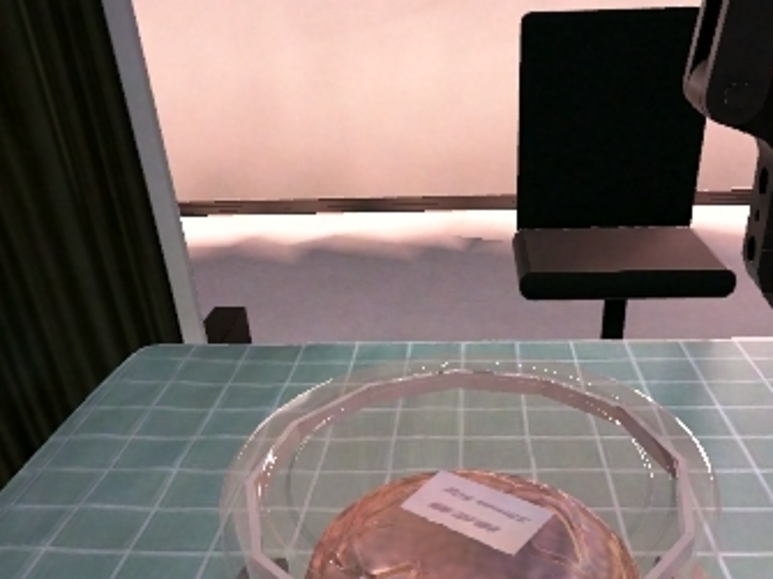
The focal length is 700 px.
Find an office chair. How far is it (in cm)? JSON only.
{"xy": [596, 100], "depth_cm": 153.9}
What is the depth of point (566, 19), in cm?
146.4
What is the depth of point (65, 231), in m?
0.91
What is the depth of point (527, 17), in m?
1.47
